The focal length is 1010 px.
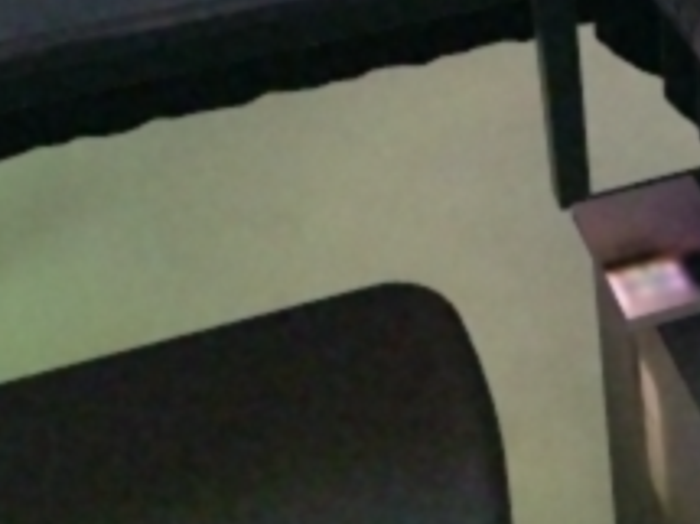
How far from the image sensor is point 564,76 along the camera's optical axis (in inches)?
53.04

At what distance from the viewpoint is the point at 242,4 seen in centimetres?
49.1

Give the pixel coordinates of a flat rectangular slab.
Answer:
(639, 265)

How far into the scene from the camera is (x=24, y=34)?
508 millimetres

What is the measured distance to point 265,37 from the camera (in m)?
0.498

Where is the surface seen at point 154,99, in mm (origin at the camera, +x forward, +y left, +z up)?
(1402, 252, 217)

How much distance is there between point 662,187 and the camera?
2.100ft

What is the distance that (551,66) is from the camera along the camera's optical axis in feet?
4.381

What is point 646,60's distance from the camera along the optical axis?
4.116 feet

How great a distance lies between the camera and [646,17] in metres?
1.216

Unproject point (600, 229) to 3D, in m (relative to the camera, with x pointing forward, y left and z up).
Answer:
(0.623, -0.159, 0.021)
